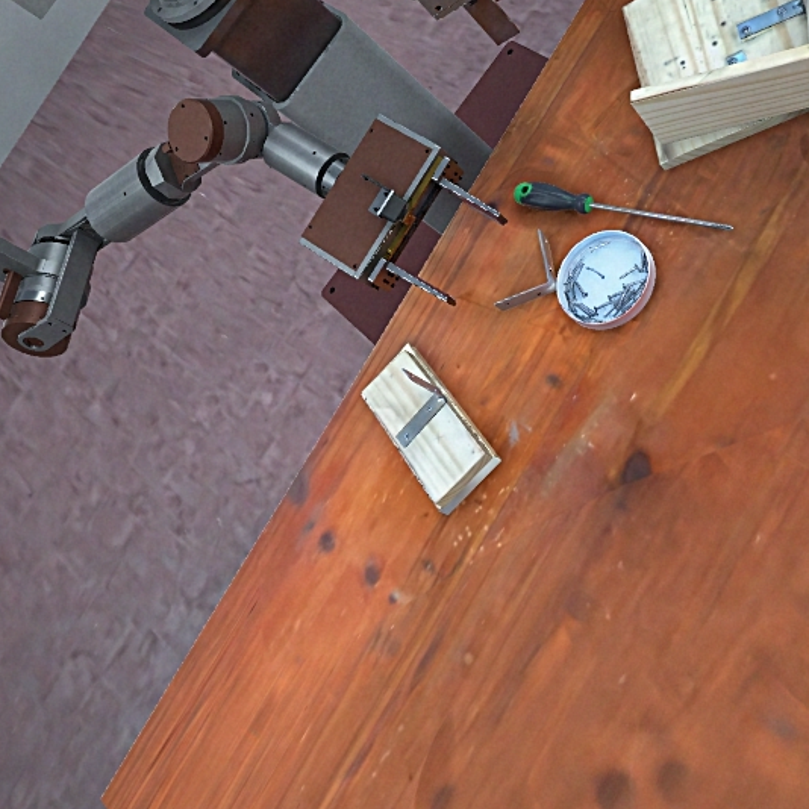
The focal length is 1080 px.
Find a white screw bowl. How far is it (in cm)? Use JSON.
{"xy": [623, 247], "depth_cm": 101.9}
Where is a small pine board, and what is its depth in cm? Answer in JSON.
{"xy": [438, 453], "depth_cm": 100.1}
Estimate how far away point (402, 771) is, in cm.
92.4
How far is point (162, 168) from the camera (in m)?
1.161
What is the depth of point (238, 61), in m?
1.240
